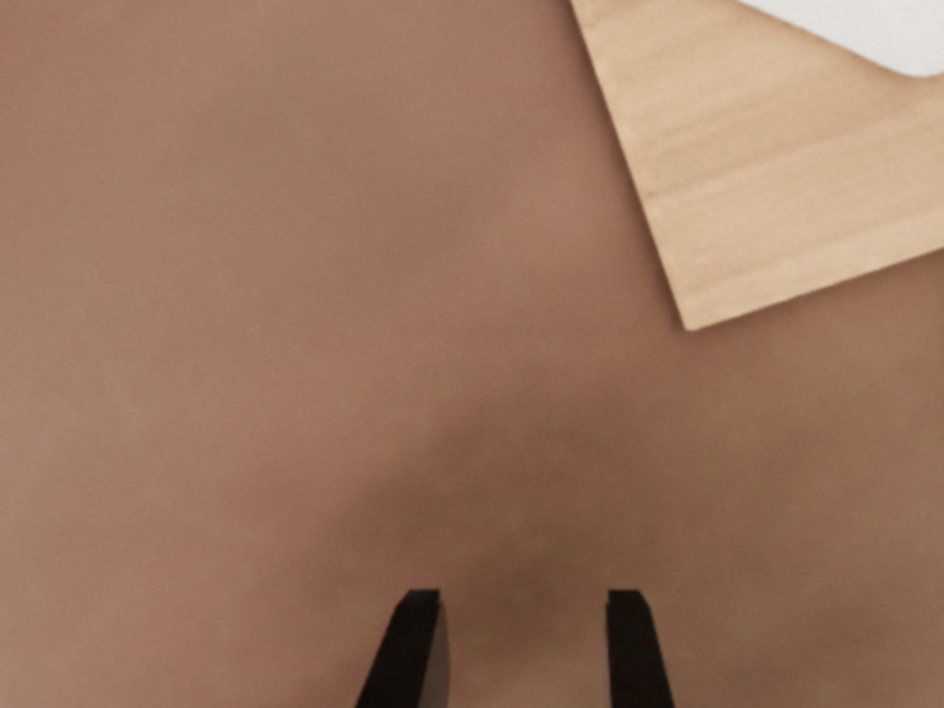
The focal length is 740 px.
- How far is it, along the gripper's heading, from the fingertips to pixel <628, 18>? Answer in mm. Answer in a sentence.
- Counting only the direction the gripper points, pixel <628, 18> is ahead of the jaw tips by 149 millimeters.
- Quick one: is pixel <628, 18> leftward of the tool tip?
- No.
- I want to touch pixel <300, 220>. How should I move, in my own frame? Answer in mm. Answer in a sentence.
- In the end effector's own frame, reaching pixel <300, 220> takes a move of 92 millimeters left, 29 millimeters up and 166 millimeters forward.
